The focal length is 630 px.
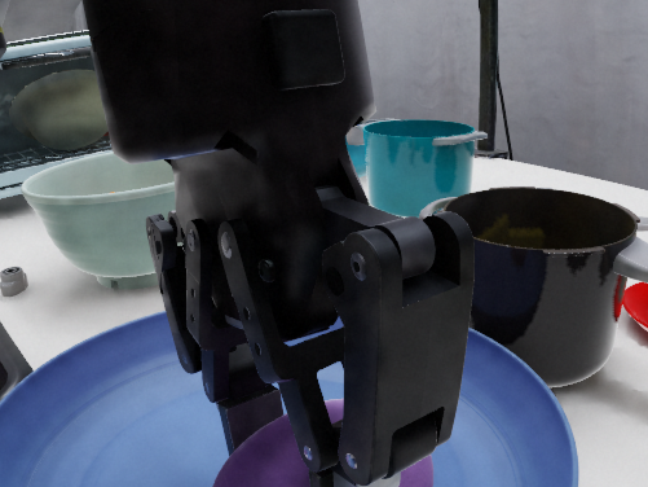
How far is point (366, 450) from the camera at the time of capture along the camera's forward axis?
0.430ft

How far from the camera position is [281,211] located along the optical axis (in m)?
0.144

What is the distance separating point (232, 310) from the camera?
182mm

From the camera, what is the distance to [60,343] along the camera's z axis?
38.6 centimetres

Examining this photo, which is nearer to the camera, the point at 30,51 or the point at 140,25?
the point at 140,25

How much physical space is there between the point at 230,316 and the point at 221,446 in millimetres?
119

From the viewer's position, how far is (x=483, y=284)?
0.313m

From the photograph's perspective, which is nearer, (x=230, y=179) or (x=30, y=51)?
(x=230, y=179)

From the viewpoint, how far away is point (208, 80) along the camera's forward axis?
0.445ft

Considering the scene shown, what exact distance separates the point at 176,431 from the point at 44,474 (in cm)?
6.8

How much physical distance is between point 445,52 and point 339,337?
1.100m

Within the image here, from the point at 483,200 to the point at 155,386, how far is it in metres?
0.227

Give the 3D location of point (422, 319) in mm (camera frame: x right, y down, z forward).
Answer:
(20, 15, 124)

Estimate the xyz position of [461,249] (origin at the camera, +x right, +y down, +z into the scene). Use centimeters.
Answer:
(2.8, 0.1, 12.5)

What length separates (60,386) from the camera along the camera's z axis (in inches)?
11.44

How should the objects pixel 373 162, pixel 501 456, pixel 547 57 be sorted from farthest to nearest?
pixel 547 57, pixel 373 162, pixel 501 456

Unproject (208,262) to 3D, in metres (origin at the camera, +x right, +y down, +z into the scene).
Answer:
(-0.033, 0.005, 0.180)

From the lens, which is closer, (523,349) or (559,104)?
(523,349)

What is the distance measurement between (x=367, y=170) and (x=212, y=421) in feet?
1.249

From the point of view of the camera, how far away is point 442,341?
13.0cm

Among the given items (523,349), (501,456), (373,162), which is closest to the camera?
(501,456)

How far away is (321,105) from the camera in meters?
0.144

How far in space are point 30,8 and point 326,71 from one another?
0.074 meters
